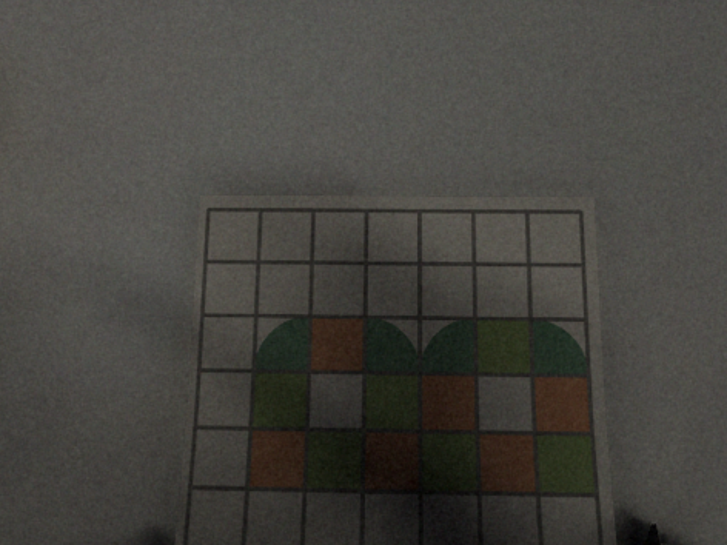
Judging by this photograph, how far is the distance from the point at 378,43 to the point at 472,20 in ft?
0.08

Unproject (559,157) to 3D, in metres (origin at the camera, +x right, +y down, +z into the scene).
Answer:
(0.045, -0.026, 0.117)

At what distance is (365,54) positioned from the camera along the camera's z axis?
123 mm

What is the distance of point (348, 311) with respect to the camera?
0.11 m

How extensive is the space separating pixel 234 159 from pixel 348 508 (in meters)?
0.08

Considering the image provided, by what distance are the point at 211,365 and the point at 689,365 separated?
4.00 inches

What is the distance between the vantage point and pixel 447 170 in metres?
0.12

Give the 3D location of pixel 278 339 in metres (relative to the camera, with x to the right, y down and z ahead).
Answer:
(-0.018, 0.014, 0.110)

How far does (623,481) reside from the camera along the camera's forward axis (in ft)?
0.34

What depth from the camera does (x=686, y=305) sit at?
11.1 cm

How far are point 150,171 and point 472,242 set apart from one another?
2.98 inches

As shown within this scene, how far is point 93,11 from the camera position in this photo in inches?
5.02

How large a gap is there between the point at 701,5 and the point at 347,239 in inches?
4.04

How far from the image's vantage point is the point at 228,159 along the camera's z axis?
12.0cm

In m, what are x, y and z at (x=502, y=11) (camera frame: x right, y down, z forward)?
(0.034, -0.063, 0.124)

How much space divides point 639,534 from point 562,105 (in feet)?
0.31

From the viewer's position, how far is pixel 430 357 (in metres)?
0.11

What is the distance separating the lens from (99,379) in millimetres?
112
